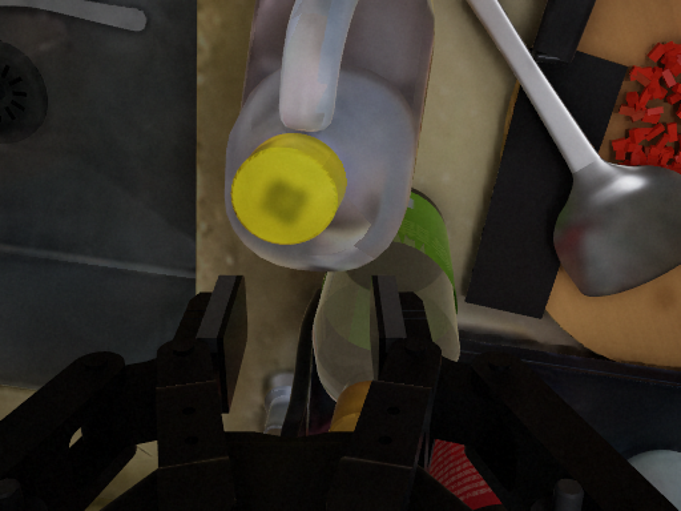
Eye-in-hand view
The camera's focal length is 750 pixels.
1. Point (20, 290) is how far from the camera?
Maybe 0.771 m.
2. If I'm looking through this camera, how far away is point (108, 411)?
Depth: 0.165 m.
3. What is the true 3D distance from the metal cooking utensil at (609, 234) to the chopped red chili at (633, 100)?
They're about 0.082 m apart.
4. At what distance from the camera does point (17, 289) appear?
0.773 m.
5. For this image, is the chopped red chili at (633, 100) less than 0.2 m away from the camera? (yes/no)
No
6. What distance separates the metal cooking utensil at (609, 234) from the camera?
It's about 0.463 m away.
